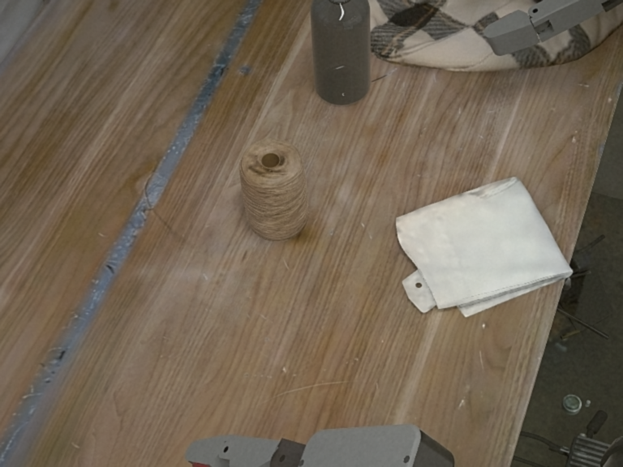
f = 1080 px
direct distance the dark grey bottle @ [337, 75]–the brown twine spool @ [277, 166] = 18.6cm.
measured depth of the brown twine spool @ [277, 166] = 111.5cm.
depth at the white folded cloth @ [493, 268] = 114.1cm.
sensor-to-dark grey bottle @ [337, 75] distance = 124.7cm.
depth to the spot at [174, 412] = 107.7cm.
